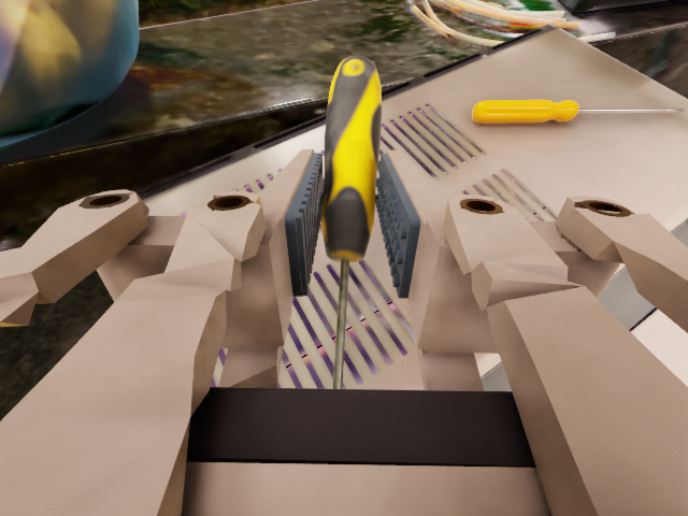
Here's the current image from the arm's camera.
Question: how far ahead along the gripper direction is the long tube located at (515, 18)
Answer: 0.358 metres

Question: Are my finger tips less than 0.1 metres off from the yellow screwdriver located at (534, 109)? (Y/N)
Answer: N

Question: Must the jaws be moved left so they line up with the long tube located at (515, 18)? (Y/N)
Answer: N

Question: Where is the curved tube located at (502, 24) left-right relative to the gripper fingers, and how far?
Answer: right: 0.195 metres

Question: I need the approach-axis distance from the fingertips to the curved tube located at (502, 24).
Answer: 0.364 metres

